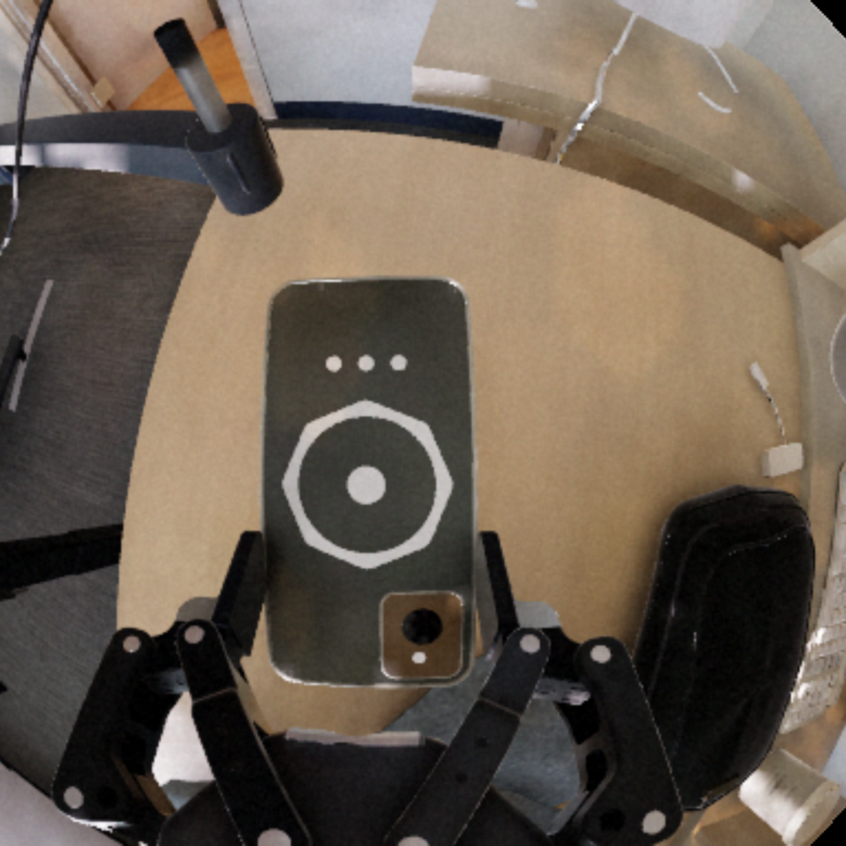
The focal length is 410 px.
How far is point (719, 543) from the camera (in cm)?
18.5
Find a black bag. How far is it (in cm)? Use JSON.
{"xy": [743, 670], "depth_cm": 15.7}
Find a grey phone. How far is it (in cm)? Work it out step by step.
Location: (382, 432)
Opposite edges: (260, 481), (477, 481)
Size in pixels = 477 - 260 = 217 px
Actual size: about 7.3 cm
Distance from the camera = focal length * actual size / size in pixels = 410 * 7.3 / 217 = 13.8 cm
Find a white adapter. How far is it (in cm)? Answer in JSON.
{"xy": [776, 457], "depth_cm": 23.2}
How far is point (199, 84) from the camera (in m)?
0.079
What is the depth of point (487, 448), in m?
0.251
